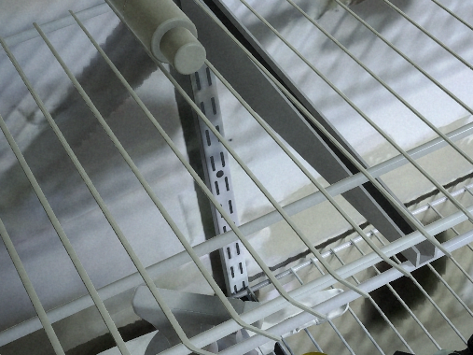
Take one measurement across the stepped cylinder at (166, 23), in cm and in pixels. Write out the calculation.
Real size ~ 3.2 cm
Edge pixels: (142, 44), (182, 11)
Size in the image = sqrt((182 - 142)**2 + (44 - 11)**2) = 52 px
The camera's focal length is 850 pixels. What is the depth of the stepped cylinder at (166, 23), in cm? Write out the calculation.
Depth = focal length * real size / size in the image = 850 * 3.2 / 52 = 52.3 cm
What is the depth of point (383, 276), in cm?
43.5
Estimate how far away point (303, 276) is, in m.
0.981
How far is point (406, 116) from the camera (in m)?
0.884
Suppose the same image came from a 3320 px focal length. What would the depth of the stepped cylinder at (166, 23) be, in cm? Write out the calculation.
Depth = focal length * real size / size in the image = 3320 * 3.2 / 52 = 204.3 cm
